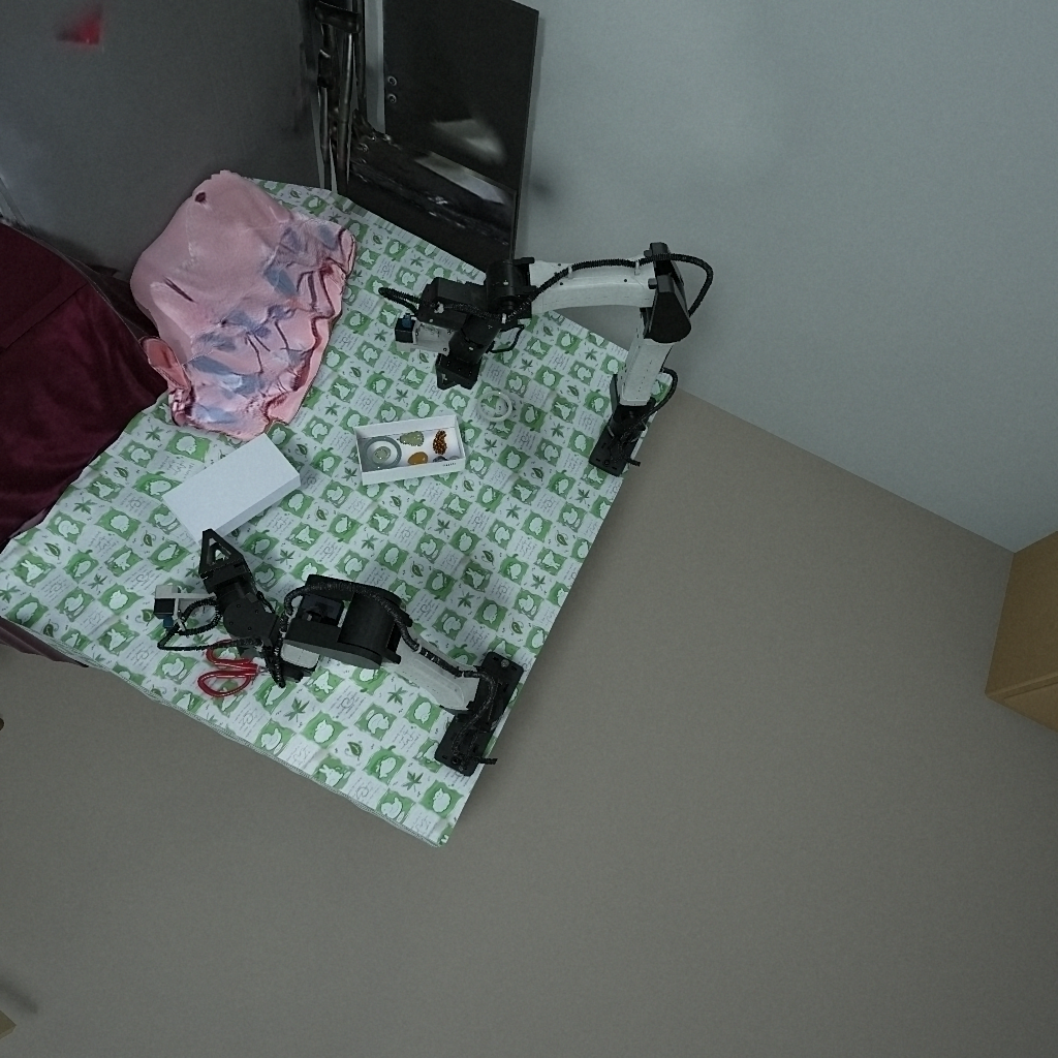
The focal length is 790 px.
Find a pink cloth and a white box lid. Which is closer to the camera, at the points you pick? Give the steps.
Pink cloth: pixel (230, 367), depth ≈ 147.1 cm
White box lid: pixel (215, 504), depth ≈ 124.0 cm
Comparison: 124.0 < 147.1
Answer: white box lid
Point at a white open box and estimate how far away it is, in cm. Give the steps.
Pixel: (373, 476)
Edge pixels: (358, 455), (461, 441)
Apparent size = √((461 − 358)² + (455 − 441)²) = 104 px
Physical size ≈ 19.2 cm
Depth = focal length × physical size ÷ apparent size = 790 × 19.2 ÷ 104 = 145.8 cm
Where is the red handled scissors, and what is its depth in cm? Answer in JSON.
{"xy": [263, 671], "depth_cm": 127.9}
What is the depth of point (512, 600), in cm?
139.6
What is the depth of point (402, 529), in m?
1.419
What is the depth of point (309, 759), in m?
1.239
